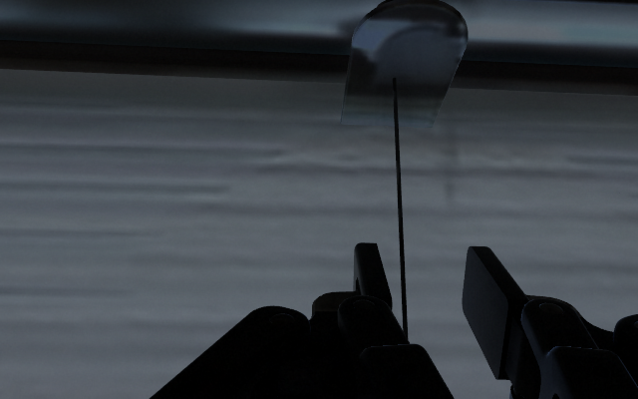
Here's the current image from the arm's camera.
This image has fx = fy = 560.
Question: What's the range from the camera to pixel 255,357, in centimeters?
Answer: 10.5

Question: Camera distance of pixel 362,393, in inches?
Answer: 4.0

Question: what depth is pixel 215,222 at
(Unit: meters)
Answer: 0.213

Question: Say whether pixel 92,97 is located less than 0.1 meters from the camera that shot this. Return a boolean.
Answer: False

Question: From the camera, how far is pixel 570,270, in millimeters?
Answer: 211

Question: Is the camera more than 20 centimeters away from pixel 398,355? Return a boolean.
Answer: False

